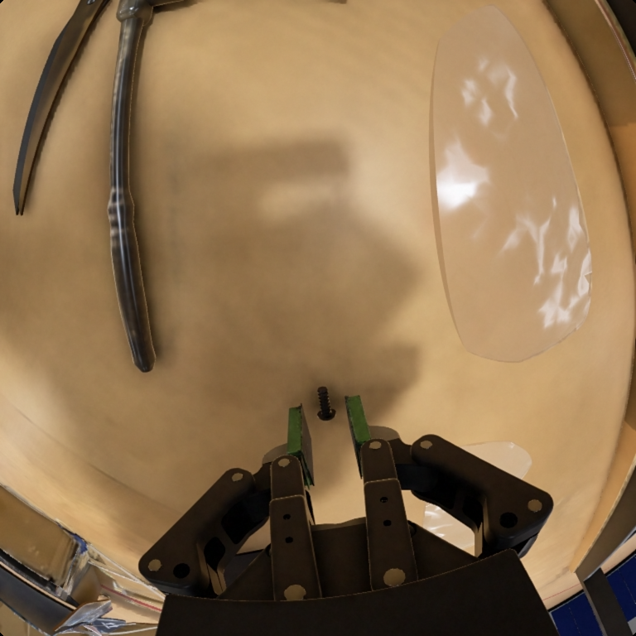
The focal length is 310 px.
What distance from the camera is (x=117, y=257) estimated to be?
4.60 inches

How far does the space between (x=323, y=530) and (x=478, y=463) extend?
0.185ft

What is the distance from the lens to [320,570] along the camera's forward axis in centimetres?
6.6

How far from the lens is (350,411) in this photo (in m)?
0.14

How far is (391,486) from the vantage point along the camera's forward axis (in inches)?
3.35

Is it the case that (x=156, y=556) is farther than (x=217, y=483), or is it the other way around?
(x=217, y=483)

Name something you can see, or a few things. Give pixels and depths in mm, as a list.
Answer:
- clear plastic sheet (527, 266): 128 mm

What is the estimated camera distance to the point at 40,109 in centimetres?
8.8

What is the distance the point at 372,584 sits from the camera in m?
0.06

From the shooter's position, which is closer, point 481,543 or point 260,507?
point 481,543

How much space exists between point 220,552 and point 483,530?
0.09 m

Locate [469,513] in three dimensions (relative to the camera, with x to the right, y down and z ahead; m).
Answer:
(0.055, 0.071, 0.087)

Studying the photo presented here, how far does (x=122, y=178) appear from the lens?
0.348ft

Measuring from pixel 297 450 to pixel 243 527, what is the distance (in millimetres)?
41

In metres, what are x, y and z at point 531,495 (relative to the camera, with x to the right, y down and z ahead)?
(0.065, 0.055, 0.068)

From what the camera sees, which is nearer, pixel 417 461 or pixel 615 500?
pixel 417 461

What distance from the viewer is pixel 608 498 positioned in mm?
274

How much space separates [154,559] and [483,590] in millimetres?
96
